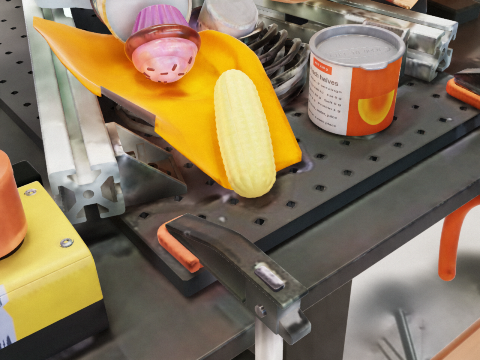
closer one (the yellow corn located at (238, 111), the clamp located at (273, 318)): The clamp.
measured depth of the black cable coil located at (281, 56): 495 mm.
the yellow corn located at (238, 111)_width: 33 mm.
the cupcake located at (151, 53) depth value: 407 mm.
the cupcake located at (151, 53) width: 46 mm.
